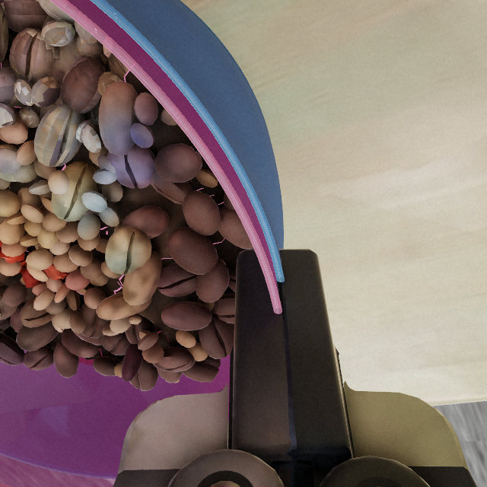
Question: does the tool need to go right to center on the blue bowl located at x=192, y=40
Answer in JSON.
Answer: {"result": false}

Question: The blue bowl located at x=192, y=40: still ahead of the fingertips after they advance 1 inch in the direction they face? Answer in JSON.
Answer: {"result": false}

